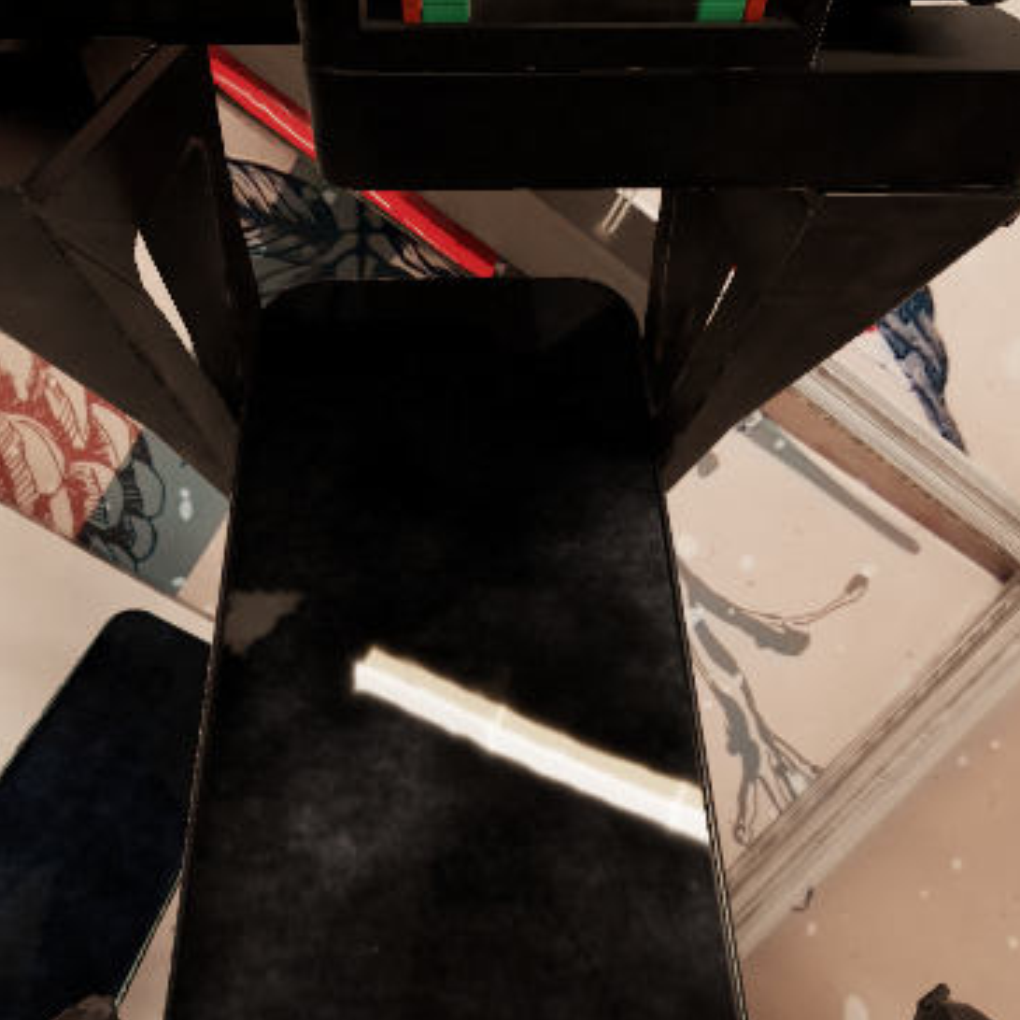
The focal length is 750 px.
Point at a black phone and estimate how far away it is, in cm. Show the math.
Position in the image: (368, 984)
Edge pixels: (187, 826), (714, 807)
Span in the image = √((714 − 187)² + (826 − 807)²) = 527 px
True span ≈ 7.1 cm
Depth = focal length × true span / span in the image = 750 × 7.1 / 527 = 10.1 cm
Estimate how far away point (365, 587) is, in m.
0.12
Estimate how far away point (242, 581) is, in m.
0.12
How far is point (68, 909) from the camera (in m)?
0.25
